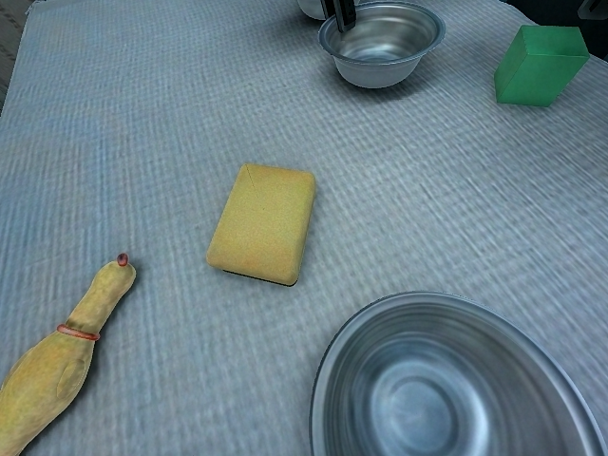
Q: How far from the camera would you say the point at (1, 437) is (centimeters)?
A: 15.3 cm
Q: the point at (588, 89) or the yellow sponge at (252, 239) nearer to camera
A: The yellow sponge at (252, 239)
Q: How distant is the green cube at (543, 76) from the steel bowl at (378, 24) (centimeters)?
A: 18.8 cm
